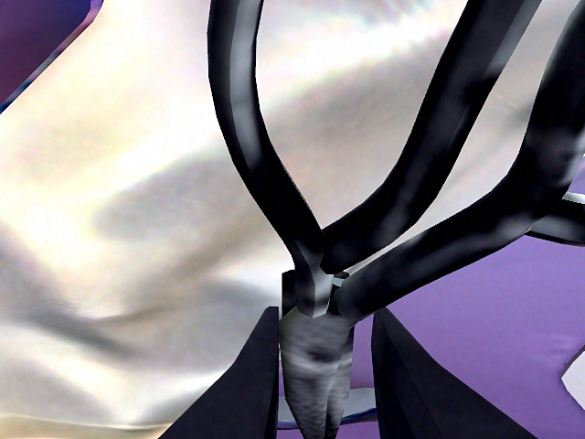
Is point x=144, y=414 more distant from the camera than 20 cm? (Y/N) Y.
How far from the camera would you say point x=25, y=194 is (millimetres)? Roughly 171 mm.
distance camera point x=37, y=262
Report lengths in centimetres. Roughly 19.5 cm.
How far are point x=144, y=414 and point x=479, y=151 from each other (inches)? Roughly 9.1 in.
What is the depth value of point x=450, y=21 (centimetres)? Roughly 14.2 cm.
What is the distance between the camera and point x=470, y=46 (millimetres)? Roughly 82 mm.
